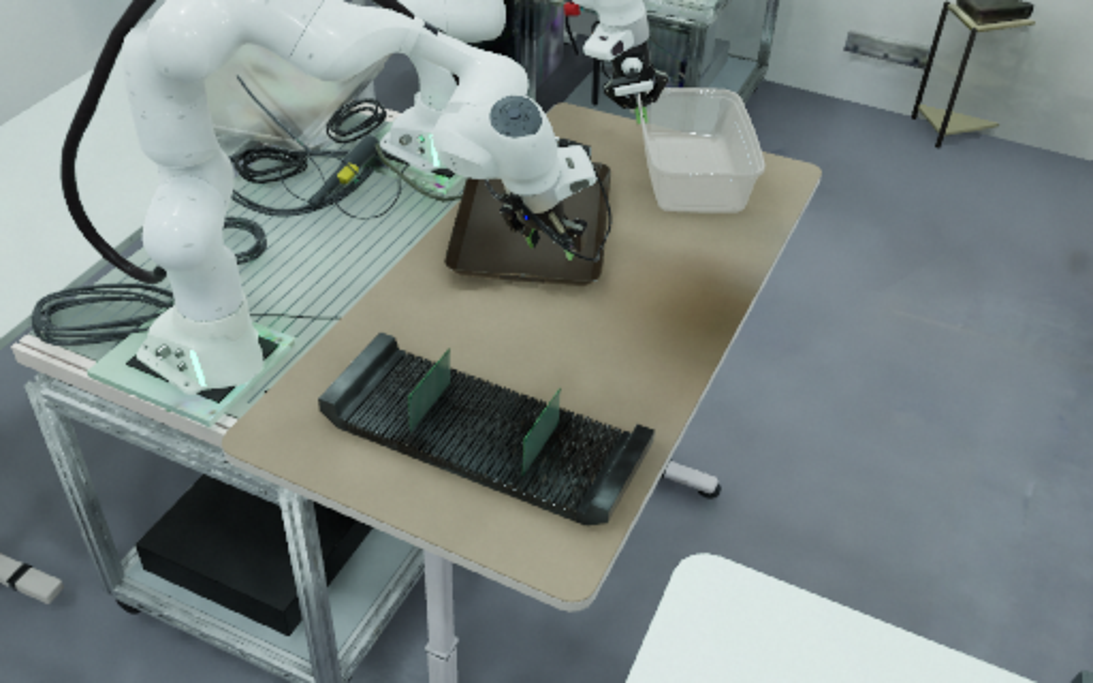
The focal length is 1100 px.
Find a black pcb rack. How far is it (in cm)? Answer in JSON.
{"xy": [573, 464], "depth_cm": 161.5}
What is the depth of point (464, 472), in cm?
161.1
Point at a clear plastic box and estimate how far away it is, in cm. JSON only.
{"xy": [686, 148], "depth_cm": 231.6}
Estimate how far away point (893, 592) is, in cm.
264.4
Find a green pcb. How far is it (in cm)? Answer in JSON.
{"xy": [430, 383], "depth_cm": 166.0}
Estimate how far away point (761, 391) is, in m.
3.155
